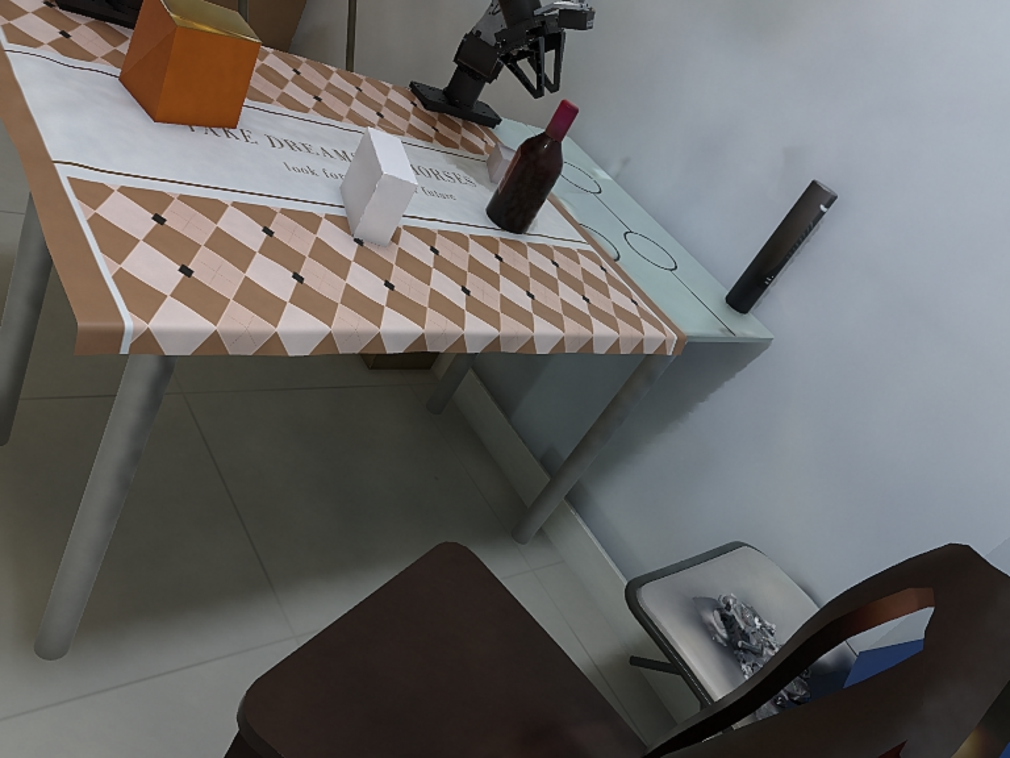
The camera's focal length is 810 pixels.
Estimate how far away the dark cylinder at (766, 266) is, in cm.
140.6
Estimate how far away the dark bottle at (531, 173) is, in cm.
121.1
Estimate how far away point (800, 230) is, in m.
1.416
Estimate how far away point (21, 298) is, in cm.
120.9
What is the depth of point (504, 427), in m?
2.034
